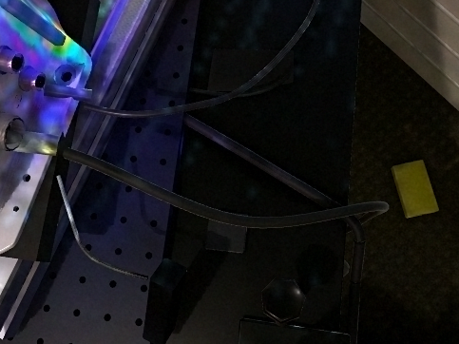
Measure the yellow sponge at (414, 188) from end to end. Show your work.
True size ≈ 11.6 cm
Endpoints: (406, 162), (422, 214)
Size in pixels = √((422 - 406)² + (214 - 162)²) = 54 px
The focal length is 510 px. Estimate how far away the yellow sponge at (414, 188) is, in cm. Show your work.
Distance from the camera = focal length · true size / size in pixels = 510 · 11.6 / 54 = 109.6 cm
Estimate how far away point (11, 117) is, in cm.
31.2
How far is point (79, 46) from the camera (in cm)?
36.9
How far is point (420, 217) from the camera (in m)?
1.101
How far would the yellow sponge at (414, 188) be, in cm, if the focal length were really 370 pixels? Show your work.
Distance from the camera = focal length · true size / size in pixels = 370 · 11.6 / 54 = 79.5 cm
